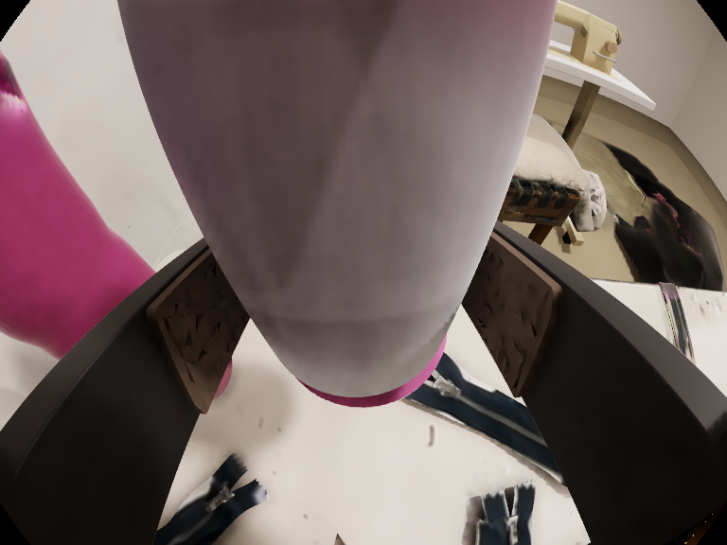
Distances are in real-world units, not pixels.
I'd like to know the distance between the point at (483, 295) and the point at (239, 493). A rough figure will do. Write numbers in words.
seven inches
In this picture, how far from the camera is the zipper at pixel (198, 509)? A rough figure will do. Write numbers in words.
five inches
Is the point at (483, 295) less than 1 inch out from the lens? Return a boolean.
false
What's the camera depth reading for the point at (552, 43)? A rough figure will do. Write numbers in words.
thirty-three inches
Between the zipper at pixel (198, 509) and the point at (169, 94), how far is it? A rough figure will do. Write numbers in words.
nine inches
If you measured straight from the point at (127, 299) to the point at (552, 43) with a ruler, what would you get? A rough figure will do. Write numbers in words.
sixty-one inches
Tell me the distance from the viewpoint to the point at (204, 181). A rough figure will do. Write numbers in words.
one inch
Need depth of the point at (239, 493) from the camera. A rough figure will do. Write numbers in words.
six inches
